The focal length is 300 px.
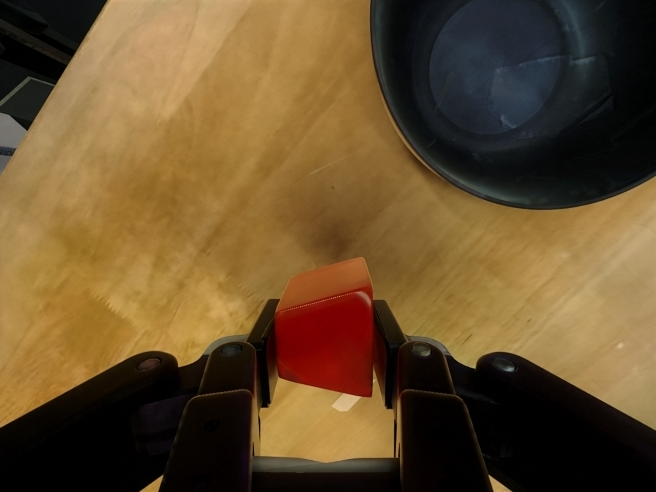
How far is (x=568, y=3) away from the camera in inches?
7.06

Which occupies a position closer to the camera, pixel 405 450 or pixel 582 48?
pixel 405 450

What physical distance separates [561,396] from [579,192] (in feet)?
0.445

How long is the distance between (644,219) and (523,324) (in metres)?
0.109

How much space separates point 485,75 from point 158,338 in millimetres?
299

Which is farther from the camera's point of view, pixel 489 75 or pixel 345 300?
pixel 489 75

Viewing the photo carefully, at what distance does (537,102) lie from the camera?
0.191 metres

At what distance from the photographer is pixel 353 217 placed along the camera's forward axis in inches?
8.40

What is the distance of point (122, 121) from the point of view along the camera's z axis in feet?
0.667

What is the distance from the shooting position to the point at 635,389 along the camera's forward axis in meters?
0.236

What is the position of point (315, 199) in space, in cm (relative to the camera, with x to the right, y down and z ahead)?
(-0.9, -3.3, 21.1)

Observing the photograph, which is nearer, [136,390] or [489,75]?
[136,390]

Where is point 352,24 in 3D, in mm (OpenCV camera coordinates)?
(16, -141, 189)

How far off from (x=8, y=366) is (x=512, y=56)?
438 mm

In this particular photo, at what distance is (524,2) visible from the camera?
181 mm

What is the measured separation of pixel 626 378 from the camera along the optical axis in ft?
0.769

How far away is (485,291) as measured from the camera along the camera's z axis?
0.222m
